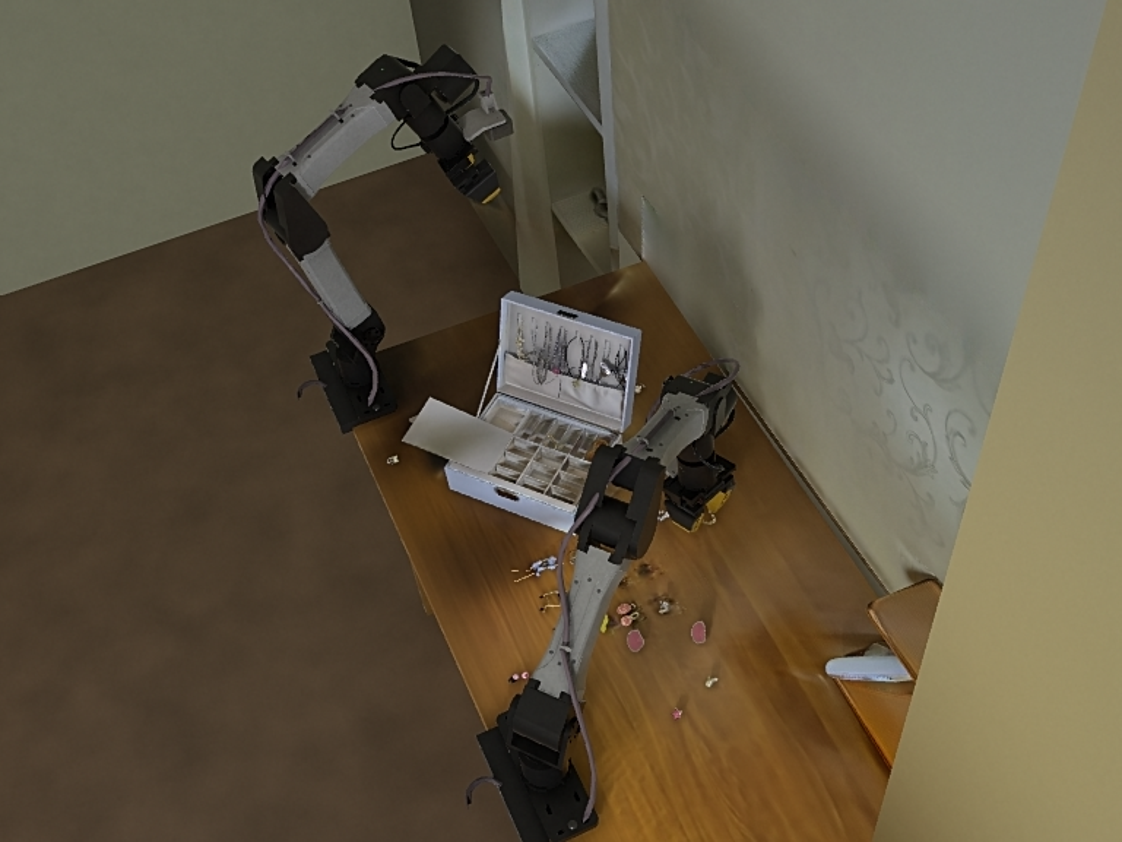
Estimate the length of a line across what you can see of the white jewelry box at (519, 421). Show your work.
Physical span ~ 32.6 cm
Edge pixels: (489, 502), (562, 307)
Span in pixels = sqrt((562 - 489)**2 + (502 - 307)**2) = 208 px
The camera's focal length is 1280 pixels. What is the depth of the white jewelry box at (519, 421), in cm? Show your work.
Depth = focal length * physical span / span in pixels = 1280 * 32.6 / 208 = 200.6 cm
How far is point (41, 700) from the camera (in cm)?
270.6
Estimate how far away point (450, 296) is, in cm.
340.3
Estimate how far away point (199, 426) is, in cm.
317.2
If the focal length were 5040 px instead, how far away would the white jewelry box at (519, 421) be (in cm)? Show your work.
Depth = focal length * physical span / span in pixels = 5040 * 32.6 / 208 = 789.9 cm
